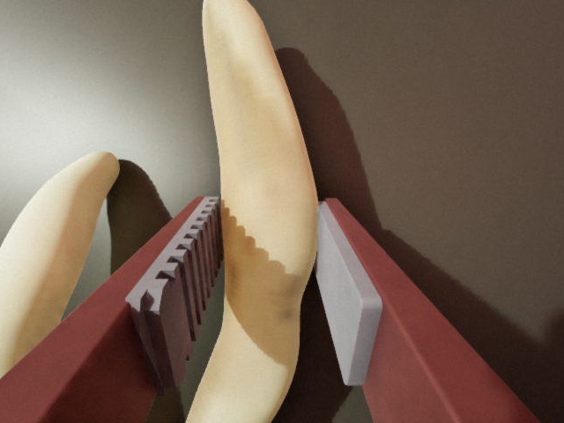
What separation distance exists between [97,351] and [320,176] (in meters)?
0.084

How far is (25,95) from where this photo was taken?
102 millimetres

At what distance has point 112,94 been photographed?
0.333 feet

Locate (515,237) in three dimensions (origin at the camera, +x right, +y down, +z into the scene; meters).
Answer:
(0.088, 0.010, 0.092)

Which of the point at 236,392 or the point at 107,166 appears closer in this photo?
the point at 236,392

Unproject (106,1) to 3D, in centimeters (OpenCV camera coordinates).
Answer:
(-7.7, -9.2, 10.5)

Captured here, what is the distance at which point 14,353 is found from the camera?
0.204ft

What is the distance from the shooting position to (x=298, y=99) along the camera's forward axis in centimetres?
9.9

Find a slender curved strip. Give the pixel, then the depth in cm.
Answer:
(236, 48), 6.6 cm

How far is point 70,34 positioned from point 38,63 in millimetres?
19

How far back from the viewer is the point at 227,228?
0.066 metres

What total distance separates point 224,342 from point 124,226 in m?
0.063

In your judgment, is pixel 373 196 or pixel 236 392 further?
pixel 373 196

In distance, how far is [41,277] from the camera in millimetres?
63

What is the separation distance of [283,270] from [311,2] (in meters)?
0.113

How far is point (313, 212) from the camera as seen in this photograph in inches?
2.52

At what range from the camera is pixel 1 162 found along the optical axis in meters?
0.100
